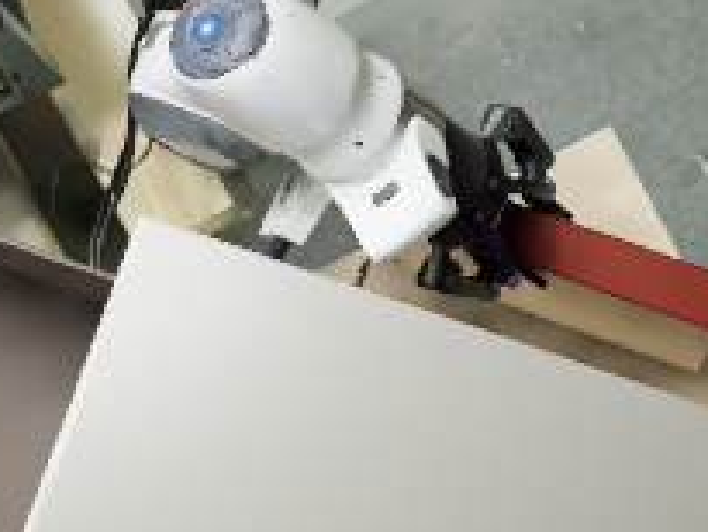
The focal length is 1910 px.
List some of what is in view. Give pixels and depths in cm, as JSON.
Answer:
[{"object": "light grey drawer cabinet", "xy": [257, 526], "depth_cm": 92.7}, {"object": "red rectangular block", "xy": [633, 302], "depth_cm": 136.3}]

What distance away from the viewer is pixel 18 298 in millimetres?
1283

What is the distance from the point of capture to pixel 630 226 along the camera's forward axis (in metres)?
1.617

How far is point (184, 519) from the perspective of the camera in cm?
93.1

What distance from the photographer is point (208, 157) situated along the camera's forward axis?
1.251 metres

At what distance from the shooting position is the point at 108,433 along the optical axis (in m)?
0.942

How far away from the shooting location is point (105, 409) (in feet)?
3.099

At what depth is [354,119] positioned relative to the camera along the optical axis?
1198 millimetres

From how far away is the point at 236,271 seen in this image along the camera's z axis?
0.949 meters
